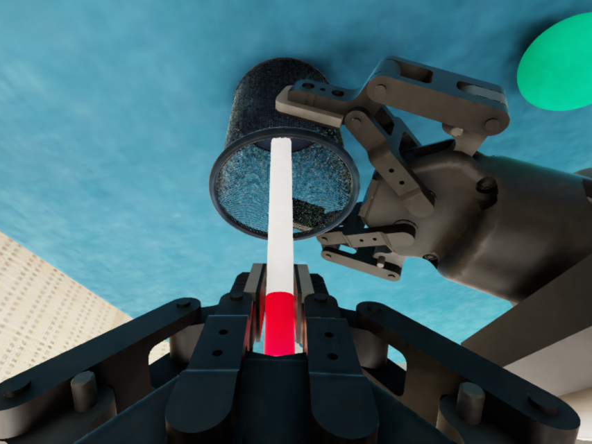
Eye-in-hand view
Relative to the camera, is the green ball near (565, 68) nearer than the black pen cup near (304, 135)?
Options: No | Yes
No

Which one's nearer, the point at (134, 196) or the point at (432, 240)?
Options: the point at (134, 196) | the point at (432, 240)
the point at (432, 240)

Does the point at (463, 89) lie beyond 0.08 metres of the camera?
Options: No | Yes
Yes

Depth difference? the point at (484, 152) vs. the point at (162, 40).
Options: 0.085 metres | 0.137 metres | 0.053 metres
0.085 metres

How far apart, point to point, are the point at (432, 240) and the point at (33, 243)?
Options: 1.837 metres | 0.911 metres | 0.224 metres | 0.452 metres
0.452 metres

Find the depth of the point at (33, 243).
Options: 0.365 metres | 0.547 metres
0.365 metres

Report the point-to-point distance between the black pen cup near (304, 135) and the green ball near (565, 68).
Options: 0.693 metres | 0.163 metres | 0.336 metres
0.163 metres

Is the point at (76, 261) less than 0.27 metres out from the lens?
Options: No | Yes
No

